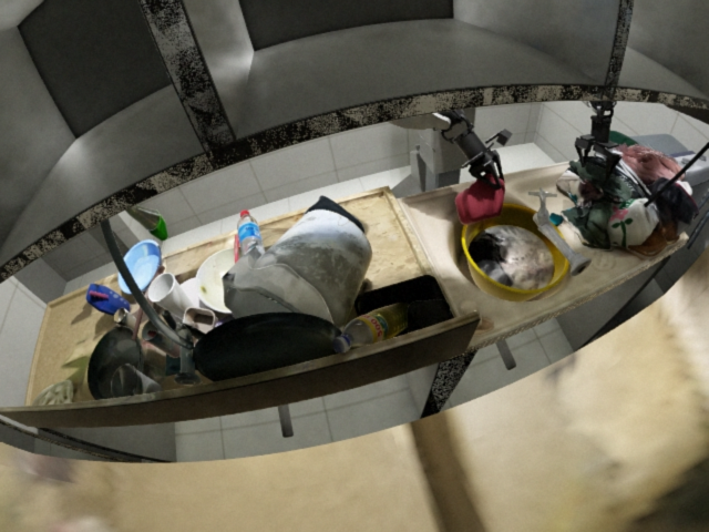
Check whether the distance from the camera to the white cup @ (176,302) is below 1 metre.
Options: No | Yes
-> Yes
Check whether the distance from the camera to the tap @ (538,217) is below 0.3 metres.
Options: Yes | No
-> No
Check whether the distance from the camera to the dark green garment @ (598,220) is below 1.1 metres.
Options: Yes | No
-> Yes
